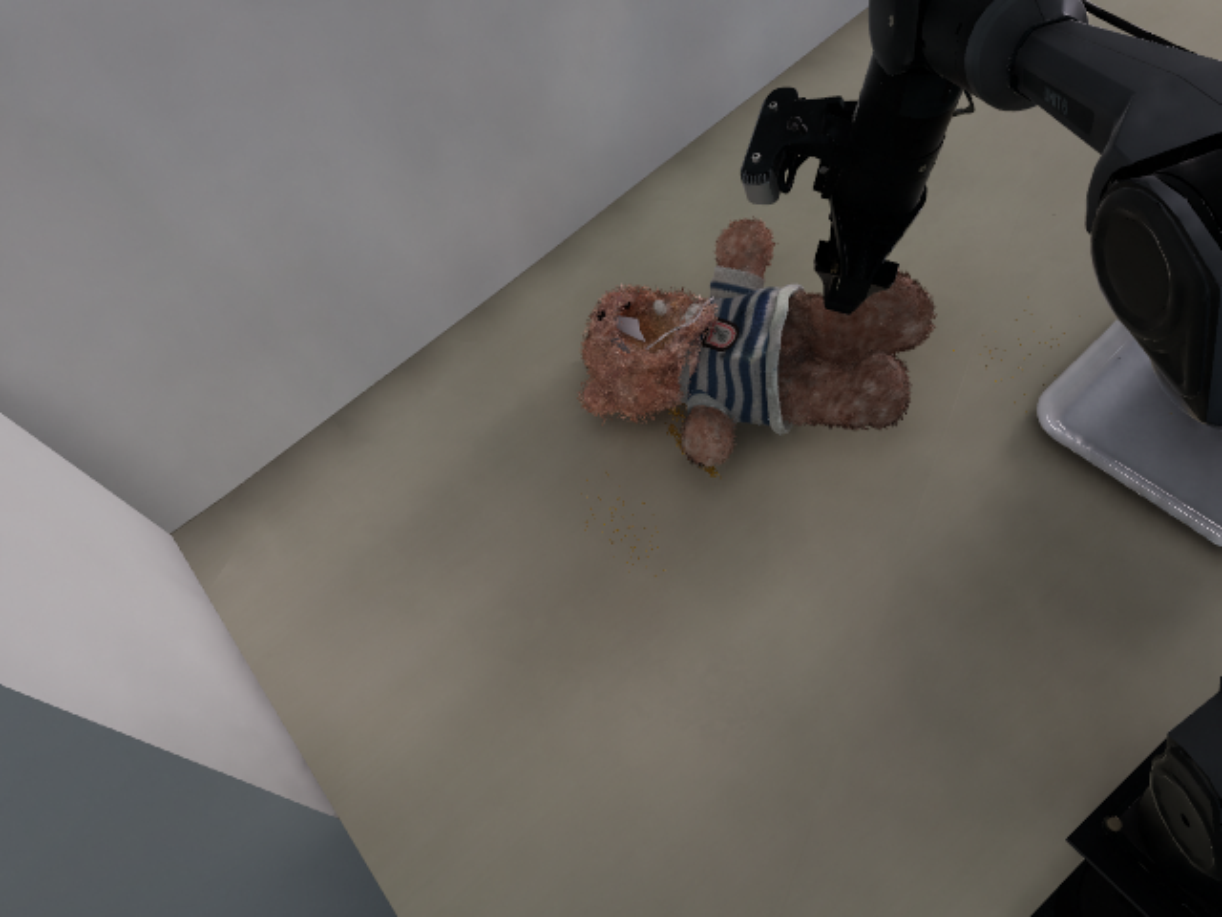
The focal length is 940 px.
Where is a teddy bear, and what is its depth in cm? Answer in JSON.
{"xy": [743, 358], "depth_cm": 75.6}
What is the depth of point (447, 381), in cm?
91.8
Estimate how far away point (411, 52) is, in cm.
73.7
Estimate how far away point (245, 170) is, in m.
0.711
